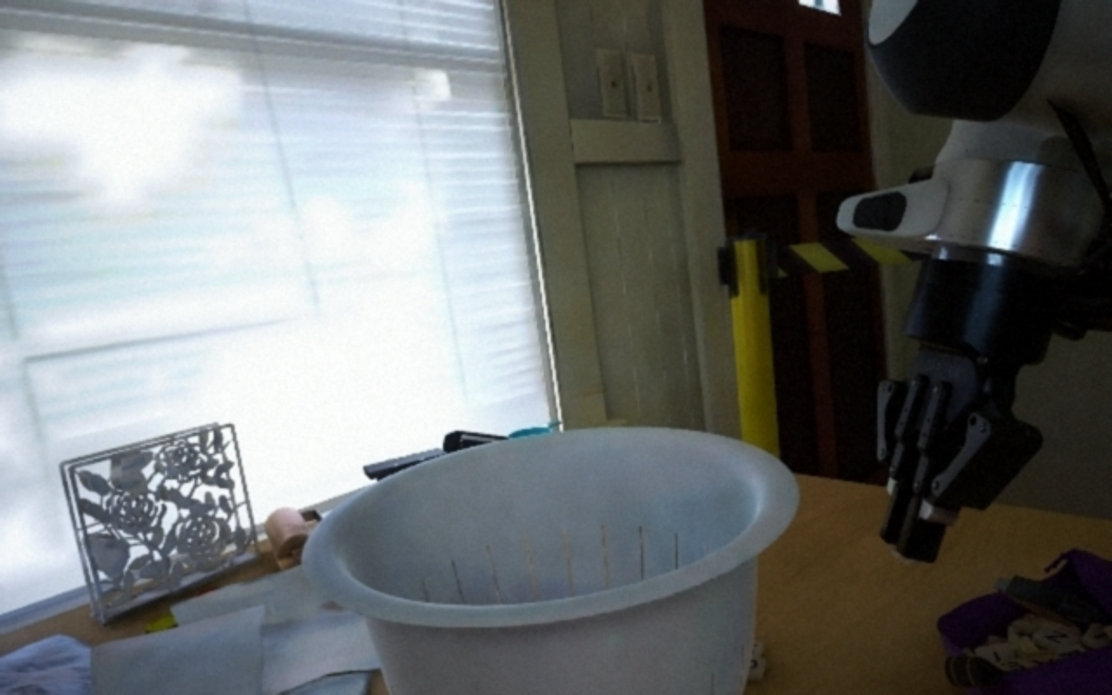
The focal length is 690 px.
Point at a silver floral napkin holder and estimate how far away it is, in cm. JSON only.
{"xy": [131, 482], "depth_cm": 67.7}
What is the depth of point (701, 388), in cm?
150.7
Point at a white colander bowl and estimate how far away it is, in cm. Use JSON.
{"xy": [395, 544], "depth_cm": 43.3}
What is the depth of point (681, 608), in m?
0.30
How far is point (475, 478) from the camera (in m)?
0.49
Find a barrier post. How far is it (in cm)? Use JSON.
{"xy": [756, 398], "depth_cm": 122.0}
